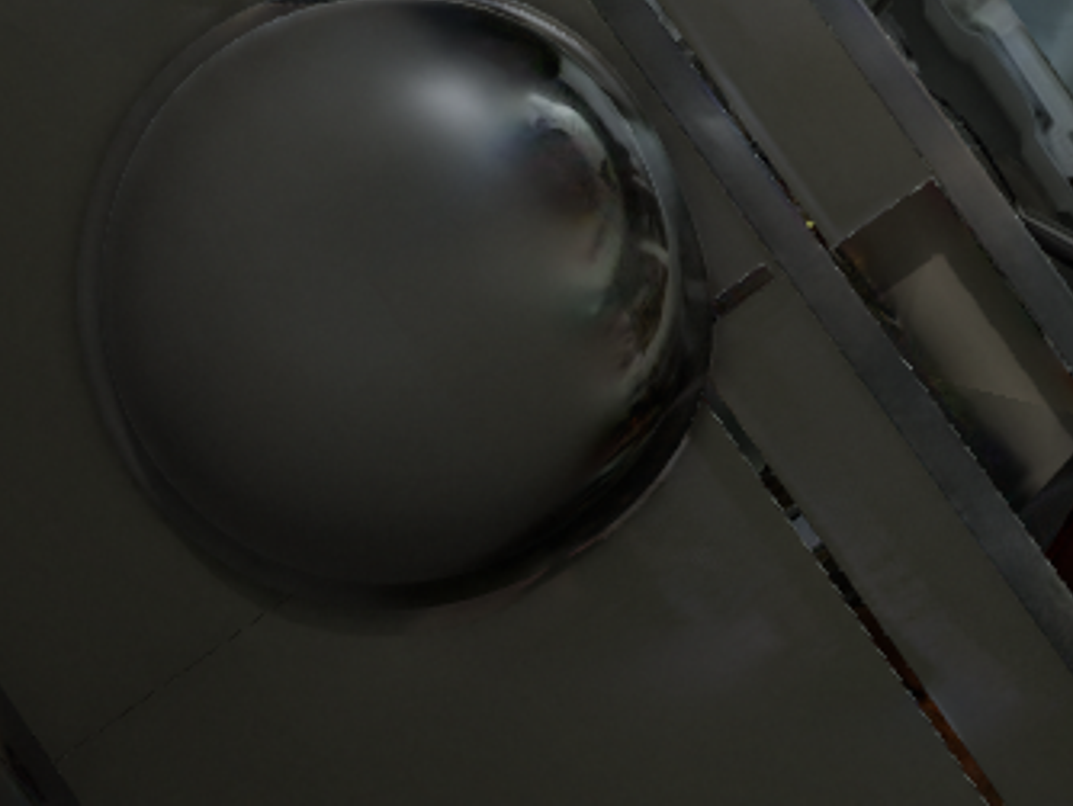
Is the breadth of the domed steel cover at [268, 271] smaller than 0.2m? Yes or no? No
Which is closer to the camera if you compare the domed steel cover at [268, 271] and the long metal rod at [1068, 245]? It looks like the domed steel cover is nearer.
